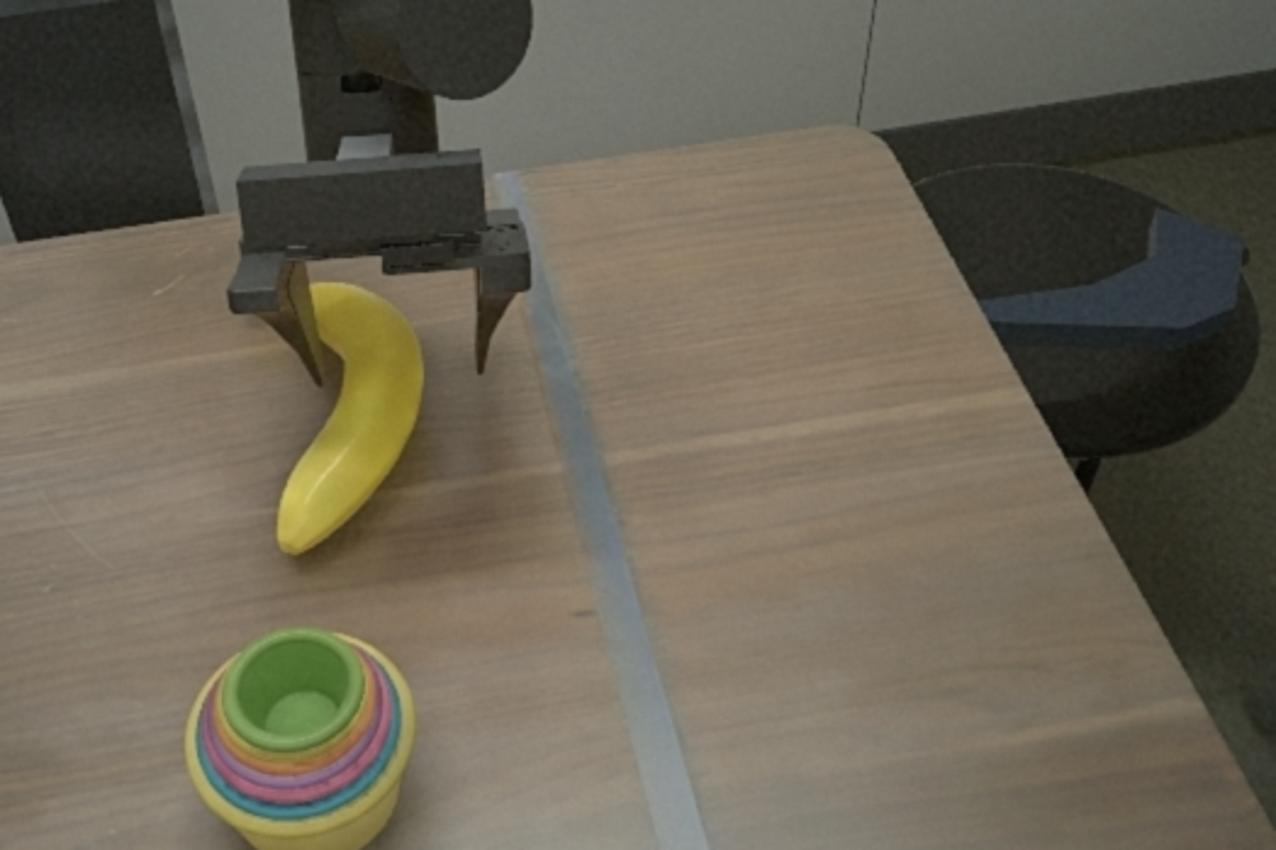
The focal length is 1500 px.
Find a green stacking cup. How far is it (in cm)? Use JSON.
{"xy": [261, 700], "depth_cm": 55.4}
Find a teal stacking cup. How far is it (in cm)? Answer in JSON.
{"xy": [220, 783], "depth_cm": 53.7}
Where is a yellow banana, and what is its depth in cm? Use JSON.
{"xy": [332, 476], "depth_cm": 66.0}
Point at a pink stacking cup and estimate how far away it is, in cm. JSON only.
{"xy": [290, 797], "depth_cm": 52.6}
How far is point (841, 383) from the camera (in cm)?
72.7
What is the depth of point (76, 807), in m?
0.589
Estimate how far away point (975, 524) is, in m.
0.666
